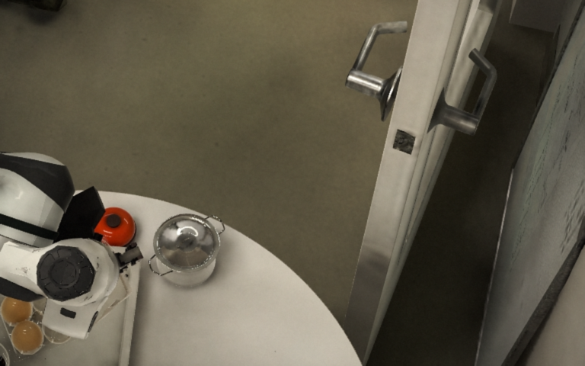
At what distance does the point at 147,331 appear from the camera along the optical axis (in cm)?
284.4

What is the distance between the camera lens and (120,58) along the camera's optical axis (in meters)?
3.90

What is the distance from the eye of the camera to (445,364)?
11.933 ft

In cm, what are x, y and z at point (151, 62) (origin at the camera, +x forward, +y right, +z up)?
(390.4, -29.2, 24.9)

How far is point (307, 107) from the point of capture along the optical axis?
3880 millimetres

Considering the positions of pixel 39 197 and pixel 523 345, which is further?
pixel 523 345

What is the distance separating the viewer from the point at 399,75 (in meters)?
2.73

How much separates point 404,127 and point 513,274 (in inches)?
30.33

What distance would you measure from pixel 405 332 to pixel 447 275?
0.15 metres

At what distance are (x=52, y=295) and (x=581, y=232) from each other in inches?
33.20

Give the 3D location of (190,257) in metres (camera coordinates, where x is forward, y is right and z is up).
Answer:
(2.832, -0.154, -0.111)

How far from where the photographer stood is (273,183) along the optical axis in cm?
379.3

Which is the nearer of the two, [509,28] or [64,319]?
[64,319]

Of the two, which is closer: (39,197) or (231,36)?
(39,197)

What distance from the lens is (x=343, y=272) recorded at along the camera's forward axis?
371.2 centimetres

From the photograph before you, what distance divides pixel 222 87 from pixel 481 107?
1.22 metres

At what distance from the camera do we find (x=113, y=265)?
247.8 cm
